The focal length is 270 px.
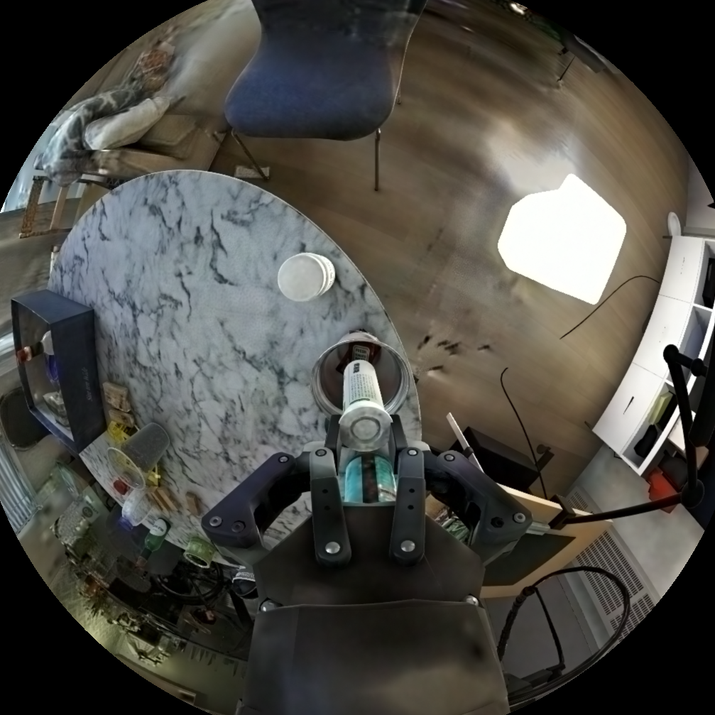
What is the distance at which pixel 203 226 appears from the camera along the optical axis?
1.012 ft

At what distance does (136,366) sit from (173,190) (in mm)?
319

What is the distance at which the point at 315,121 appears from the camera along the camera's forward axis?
48.7cm

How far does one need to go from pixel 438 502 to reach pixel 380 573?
1.784 feet

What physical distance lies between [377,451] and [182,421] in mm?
363

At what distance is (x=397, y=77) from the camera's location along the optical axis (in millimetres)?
424

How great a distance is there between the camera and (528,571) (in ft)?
2.302

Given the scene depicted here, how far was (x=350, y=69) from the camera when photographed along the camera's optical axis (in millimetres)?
427

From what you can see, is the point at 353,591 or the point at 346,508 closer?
the point at 353,591

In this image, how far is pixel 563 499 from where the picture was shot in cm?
61.2

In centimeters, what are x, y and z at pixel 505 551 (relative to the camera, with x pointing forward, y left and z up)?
(8.0, -6.3, -8.3)

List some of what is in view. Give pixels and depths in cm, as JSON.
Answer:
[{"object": "chair", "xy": [309, 82], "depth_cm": 44.0}, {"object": "cup", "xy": [147, 451], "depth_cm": 35.5}, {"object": "small white tube", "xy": [361, 370], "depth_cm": 21.1}]

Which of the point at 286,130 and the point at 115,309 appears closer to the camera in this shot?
the point at 115,309

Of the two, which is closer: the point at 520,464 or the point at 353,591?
the point at 353,591

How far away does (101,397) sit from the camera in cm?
40.7

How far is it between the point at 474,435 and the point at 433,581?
1128 millimetres

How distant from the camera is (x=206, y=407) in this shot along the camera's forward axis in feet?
1.329

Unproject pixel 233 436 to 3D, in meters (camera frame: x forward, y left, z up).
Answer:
(0.424, 0.219, -0.139)
